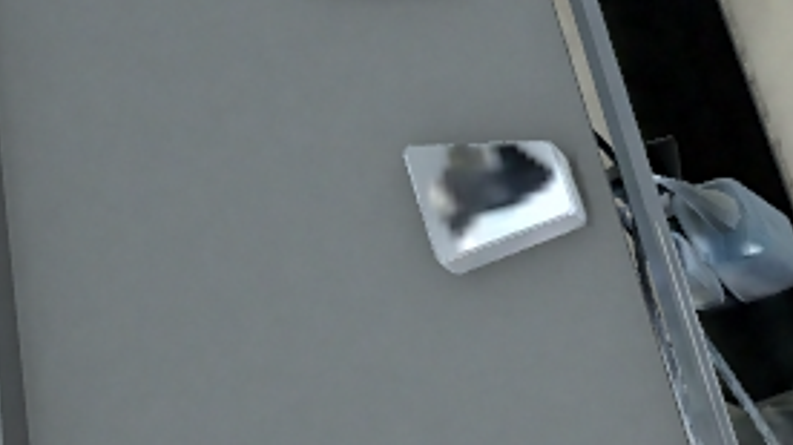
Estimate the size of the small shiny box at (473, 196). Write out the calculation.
Real size ≈ 4.8 cm
Edges: (422, 214), (568, 165)
Size in pixels = √((568 - 422)² + (214 - 165)²) = 154 px
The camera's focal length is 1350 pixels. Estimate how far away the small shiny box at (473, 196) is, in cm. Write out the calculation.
Depth = focal length · real size / size in pixels = 1350 · 4.8 / 154 = 42.1 cm
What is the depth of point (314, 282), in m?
0.439
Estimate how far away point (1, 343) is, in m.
0.461
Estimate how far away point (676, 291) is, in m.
0.393
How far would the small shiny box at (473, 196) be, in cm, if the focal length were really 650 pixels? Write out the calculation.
Depth = focal length · real size / size in pixels = 650 · 4.8 / 154 = 20.3 cm
